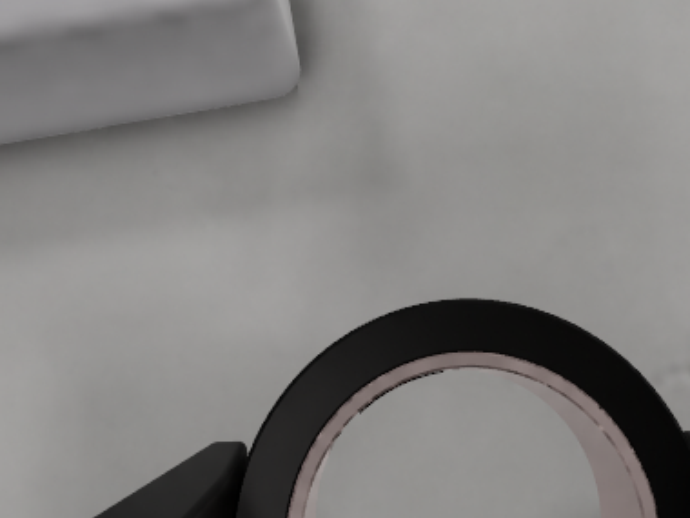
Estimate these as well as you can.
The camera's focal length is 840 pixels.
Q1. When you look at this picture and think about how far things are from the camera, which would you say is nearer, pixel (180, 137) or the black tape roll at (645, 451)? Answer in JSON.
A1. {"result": "black tape roll at (645, 451)"}

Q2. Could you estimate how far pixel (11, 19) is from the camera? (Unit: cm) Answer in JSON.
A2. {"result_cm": 15.2}

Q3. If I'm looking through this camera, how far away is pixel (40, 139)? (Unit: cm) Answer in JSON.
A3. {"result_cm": 20.6}

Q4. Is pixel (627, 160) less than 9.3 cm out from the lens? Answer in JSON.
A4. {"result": false}

